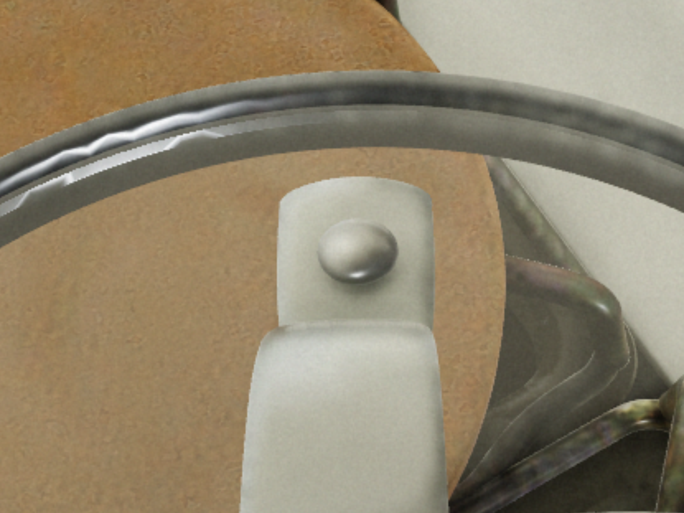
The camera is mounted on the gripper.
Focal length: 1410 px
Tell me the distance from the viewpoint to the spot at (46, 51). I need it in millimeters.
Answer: ~298 mm
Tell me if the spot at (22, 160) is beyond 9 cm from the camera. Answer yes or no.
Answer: yes
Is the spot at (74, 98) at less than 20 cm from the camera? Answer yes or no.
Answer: no
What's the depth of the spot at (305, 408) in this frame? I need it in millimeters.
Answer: ~111 mm
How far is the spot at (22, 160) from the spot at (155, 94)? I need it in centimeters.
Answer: ~12.3 cm
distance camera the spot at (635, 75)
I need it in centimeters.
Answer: ~34.1 cm
